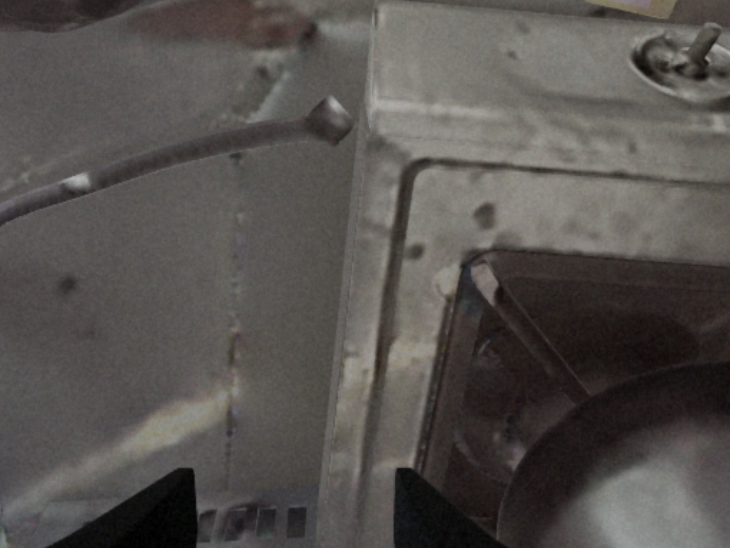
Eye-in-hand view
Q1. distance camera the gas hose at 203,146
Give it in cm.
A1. I'd estimate 27.2cm.

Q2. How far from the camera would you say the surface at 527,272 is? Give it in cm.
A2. The depth is 27.5cm.

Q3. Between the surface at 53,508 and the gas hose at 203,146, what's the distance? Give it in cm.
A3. Roughly 41.8cm.

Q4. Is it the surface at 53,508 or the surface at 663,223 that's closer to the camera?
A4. Should be the surface at 663,223.

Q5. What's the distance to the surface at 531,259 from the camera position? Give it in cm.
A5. It's 27.2cm away.

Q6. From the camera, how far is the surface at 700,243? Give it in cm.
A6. Maybe 27.5cm.

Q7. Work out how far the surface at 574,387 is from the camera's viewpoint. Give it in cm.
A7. 27.4cm.

